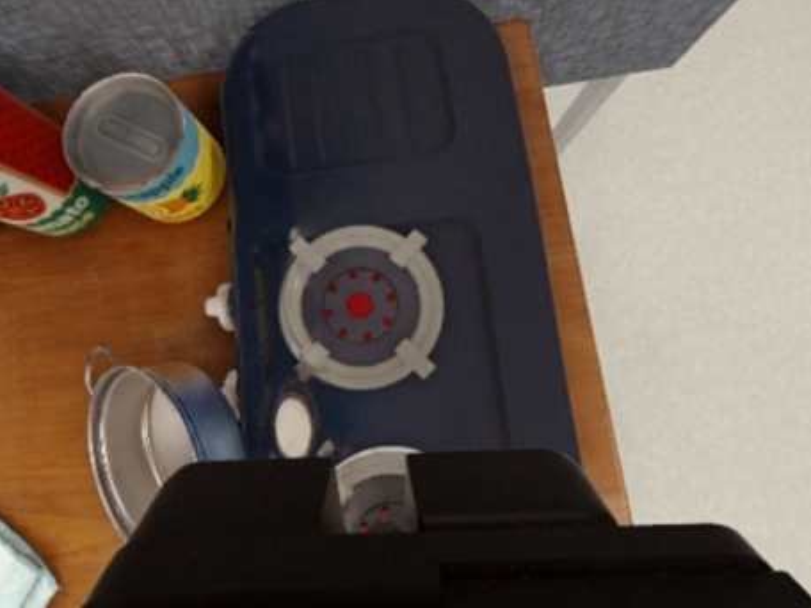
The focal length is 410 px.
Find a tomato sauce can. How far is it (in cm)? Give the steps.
Position in the image: (34, 185)
Edge pixels: (10, 223), (51, 121)
Size in the image = √((51 − 10)² + (223 − 121)²) = 110 px
Real size ≈ 6.3 cm
Depth = focal length × real size / size in the image = 410 × 6.3 / 110 = 23.5 cm
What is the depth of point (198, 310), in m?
0.254
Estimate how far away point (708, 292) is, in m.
0.879
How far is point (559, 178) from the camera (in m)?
0.248
